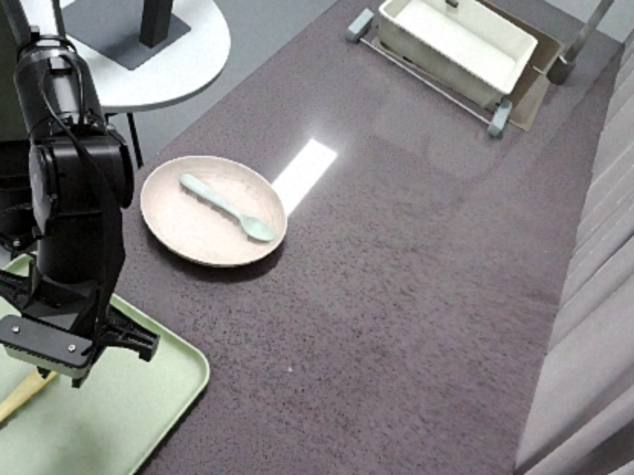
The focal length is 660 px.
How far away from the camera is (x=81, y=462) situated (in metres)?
0.64

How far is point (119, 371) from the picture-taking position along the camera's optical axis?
71.6cm

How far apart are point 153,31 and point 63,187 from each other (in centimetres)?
93.9

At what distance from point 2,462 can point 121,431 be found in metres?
0.11

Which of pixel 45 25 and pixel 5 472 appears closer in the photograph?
pixel 45 25

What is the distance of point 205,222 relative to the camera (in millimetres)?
896

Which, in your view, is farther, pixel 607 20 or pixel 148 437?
pixel 607 20

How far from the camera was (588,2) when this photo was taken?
1743 millimetres

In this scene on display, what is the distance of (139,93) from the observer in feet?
4.11

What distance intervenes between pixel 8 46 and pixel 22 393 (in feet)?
1.17

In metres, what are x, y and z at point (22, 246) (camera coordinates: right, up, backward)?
(-0.397, -0.014, -0.892)

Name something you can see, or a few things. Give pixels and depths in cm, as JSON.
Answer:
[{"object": "white rectangular container", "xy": [478, 46], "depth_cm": 148.0}, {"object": "round plate", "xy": [187, 216], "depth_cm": 89.3}, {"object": "spoon", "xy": [249, 228], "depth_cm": 90.4}]

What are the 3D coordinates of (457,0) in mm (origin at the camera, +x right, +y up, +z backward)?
(309, 518, -1501)

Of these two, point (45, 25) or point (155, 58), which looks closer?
point (45, 25)

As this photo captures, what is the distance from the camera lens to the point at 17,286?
58.3cm

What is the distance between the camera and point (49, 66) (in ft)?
1.62

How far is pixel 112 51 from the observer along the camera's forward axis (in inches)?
51.35

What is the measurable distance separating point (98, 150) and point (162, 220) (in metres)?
0.39
